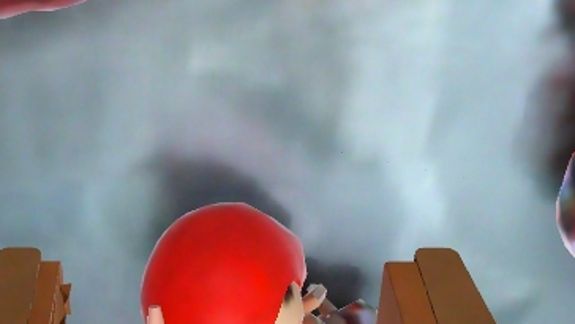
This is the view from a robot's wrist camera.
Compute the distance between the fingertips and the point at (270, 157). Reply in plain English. Measured at the fingertips, my distance to the point at (270, 157) is 2.4 centimetres.
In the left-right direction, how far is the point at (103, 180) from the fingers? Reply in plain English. For the fingers to line up with the point at (103, 180), the hand should shift 1.4 centimetres left.
